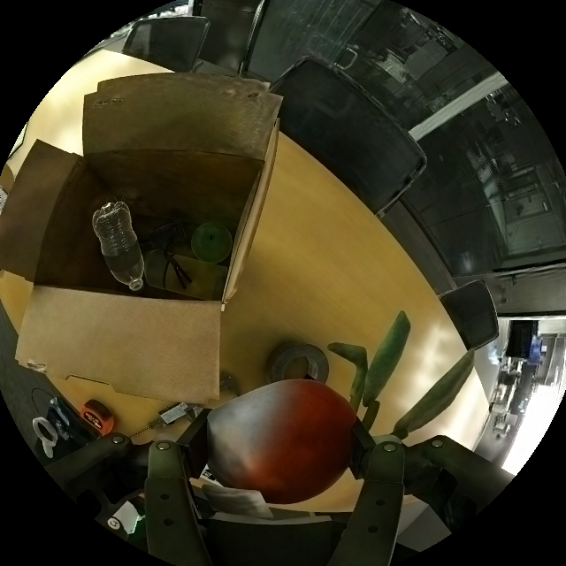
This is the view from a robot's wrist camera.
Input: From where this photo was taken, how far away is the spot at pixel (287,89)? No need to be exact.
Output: 0.40 metres
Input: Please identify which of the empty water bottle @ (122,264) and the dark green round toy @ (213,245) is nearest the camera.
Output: the empty water bottle
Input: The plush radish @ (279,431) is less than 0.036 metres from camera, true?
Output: no
